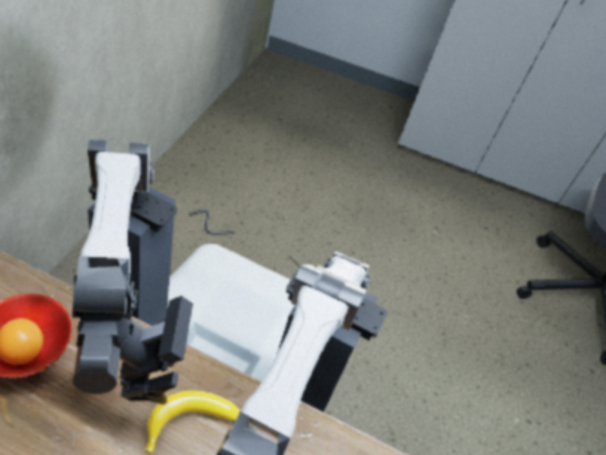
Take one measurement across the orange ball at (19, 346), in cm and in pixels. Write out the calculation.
True size ≈ 7.4 cm
Edge pixels: (19, 318), (19, 363)
Apparent size = 363 - 318 = 45 px
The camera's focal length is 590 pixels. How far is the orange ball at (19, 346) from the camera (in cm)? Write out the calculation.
Distance from the camera = focal length * true size / apparent size = 590 * 7.4 / 45 = 97.0 cm
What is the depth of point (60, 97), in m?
1.851
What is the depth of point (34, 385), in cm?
100.5
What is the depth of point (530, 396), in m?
2.107
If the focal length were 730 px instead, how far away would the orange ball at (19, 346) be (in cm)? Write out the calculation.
Distance from the camera = focal length * true size / apparent size = 730 * 7.4 / 45 = 120.0 cm
